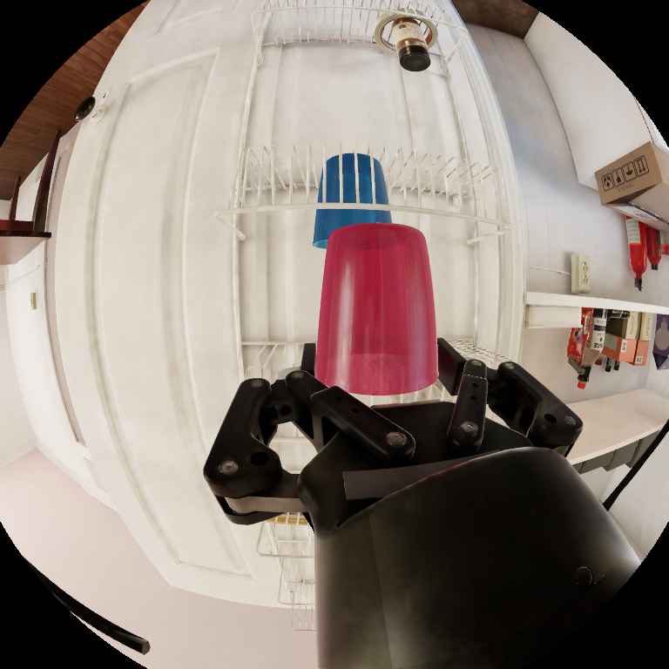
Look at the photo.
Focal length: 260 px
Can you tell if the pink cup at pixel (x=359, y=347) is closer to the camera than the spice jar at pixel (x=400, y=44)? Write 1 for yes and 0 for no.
1
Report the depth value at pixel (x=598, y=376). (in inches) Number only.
24.6
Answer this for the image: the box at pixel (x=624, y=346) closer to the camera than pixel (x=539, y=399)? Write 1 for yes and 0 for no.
0
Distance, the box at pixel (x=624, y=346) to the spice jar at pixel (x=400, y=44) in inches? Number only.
35.4
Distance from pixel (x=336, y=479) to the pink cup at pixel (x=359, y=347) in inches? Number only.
2.7
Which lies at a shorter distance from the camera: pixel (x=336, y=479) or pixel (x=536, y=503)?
pixel (x=536, y=503)
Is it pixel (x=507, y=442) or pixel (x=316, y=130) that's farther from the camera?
pixel (x=316, y=130)
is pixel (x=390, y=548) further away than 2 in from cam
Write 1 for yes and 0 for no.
0
